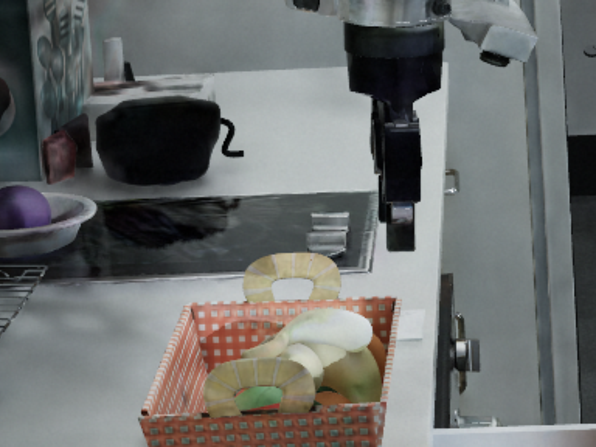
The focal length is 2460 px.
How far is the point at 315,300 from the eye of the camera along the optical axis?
201.5 centimetres

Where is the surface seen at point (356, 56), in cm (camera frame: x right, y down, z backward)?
(4.4, -12.5, -184.5)

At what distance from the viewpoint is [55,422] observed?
2062 millimetres

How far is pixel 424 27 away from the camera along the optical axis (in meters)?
1.829

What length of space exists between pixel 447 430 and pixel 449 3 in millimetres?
484

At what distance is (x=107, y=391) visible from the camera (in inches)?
83.85

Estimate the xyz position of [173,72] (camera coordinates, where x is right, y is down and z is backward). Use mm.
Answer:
(-176, -213, -3458)

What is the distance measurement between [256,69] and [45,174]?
66.6cm

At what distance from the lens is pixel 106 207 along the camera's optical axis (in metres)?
2.710

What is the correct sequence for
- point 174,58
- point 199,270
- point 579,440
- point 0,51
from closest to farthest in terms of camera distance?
point 579,440 → point 199,270 → point 0,51 → point 174,58

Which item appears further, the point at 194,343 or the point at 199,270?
the point at 199,270

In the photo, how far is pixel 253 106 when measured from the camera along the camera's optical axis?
317.3 centimetres

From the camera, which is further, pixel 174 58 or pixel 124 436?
pixel 174 58

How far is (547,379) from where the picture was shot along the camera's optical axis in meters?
3.557

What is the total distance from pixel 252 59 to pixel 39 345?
4.065ft

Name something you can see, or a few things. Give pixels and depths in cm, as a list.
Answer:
- black container (185, 134): 279.3 cm
- dark red block (61, 169): 283.4 cm
- whitish cylinder (115, 69): 327.6 cm

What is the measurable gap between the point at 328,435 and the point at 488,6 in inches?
13.98

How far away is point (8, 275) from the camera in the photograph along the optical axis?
244.8cm
